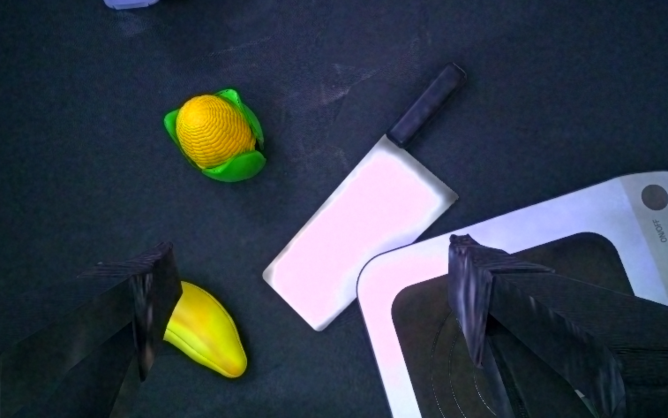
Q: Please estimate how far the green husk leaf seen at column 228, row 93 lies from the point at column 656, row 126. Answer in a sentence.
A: The green husk leaf seen at column 228, row 93 and the point at column 656, row 126 sit about 23.0 centimetres from each other.
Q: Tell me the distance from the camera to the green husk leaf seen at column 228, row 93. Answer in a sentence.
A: The estimated depth of the green husk leaf seen at column 228, row 93 from the camera is 37.0 centimetres.
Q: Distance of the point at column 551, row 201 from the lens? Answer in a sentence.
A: The estimated depth of the point at column 551, row 201 from the camera is 33.5 centimetres.
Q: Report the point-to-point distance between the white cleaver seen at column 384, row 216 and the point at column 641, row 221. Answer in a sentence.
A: The white cleaver seen at column 384, row 216 and the point at column 641, row 221 sit about 13.4 centimetres from each other.
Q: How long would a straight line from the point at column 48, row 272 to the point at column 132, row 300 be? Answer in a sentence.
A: The segment joining the point at column 48, row 272 and the point at column 132, row 300 has a length of 34.9 centimetres.
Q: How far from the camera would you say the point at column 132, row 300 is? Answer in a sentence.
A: In camera coordinates, the point at column 132, row 300 has a depth of 13.4 centimetres.
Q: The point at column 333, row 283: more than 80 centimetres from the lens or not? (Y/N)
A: N
